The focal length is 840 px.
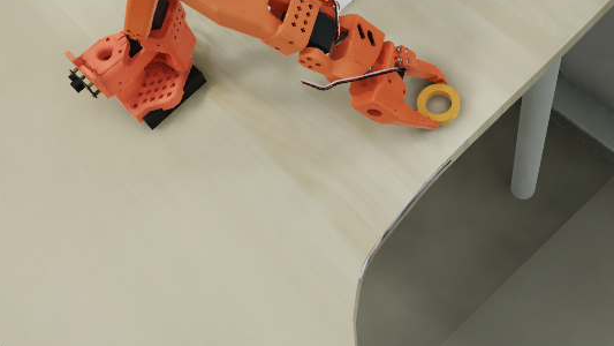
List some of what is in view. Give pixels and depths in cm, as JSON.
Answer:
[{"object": "orange circle", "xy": [421, 106], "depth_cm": 83.5}]

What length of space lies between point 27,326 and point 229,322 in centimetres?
20.6

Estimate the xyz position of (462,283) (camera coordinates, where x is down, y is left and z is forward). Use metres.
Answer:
(0.199, -0.282, 1.520)

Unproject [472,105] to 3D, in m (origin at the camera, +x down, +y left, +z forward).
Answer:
(-0.068, -0.166, 0.837)

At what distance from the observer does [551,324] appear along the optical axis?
1.463m

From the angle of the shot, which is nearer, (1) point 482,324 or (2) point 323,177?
(2) point 323,177

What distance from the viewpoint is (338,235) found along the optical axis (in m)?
0.809

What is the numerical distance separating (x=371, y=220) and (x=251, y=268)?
124 mm

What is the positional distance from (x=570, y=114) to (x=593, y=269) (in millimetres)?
298

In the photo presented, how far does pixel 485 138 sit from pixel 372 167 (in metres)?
0.841

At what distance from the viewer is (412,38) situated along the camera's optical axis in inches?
34.62

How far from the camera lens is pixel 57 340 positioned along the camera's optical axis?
817 mm

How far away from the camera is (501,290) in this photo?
1.502 metres

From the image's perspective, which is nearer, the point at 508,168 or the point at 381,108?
the point at 381,108

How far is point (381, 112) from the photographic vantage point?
2.553 ft

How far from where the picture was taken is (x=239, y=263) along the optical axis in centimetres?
81.5

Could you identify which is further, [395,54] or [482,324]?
[482,324]

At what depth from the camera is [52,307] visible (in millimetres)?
831
